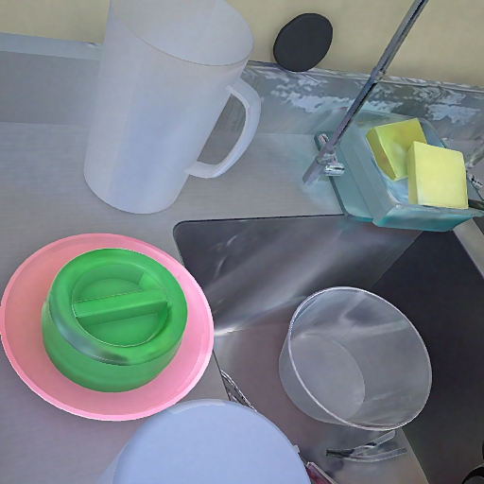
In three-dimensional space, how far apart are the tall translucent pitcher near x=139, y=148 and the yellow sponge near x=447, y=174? I get 462 mm.
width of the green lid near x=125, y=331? I'd put it at 122 mm.
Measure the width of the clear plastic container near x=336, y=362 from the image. Around 239 mm, I'd say.
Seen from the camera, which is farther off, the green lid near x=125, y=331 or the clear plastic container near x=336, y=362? It's the clear plastic container.
